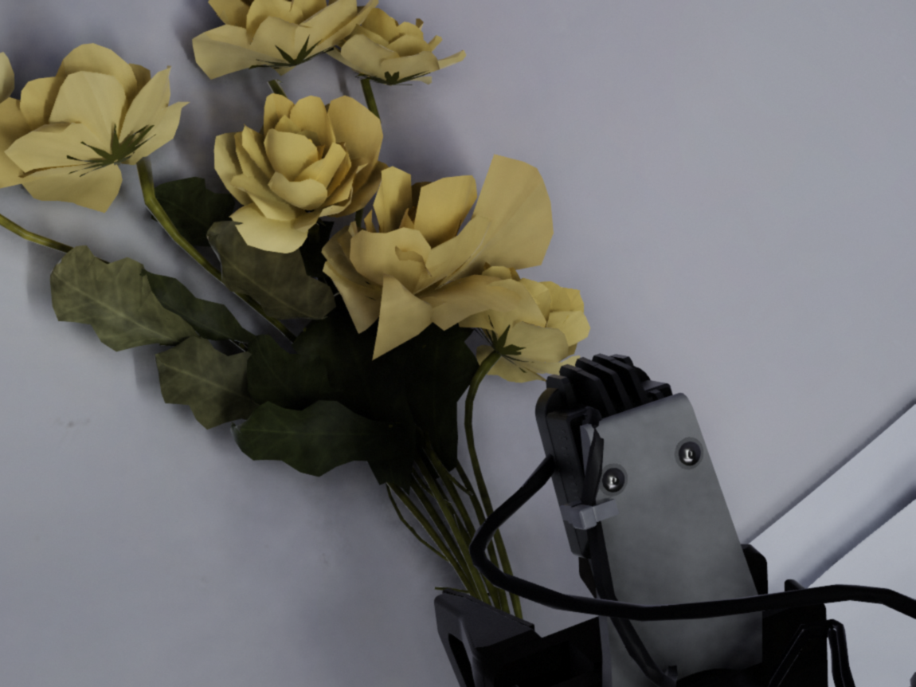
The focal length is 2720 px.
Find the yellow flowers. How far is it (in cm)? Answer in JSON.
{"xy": [397, 358], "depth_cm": 89.7}
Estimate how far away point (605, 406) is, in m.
0.755
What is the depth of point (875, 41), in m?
1.026
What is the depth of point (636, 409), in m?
0.754
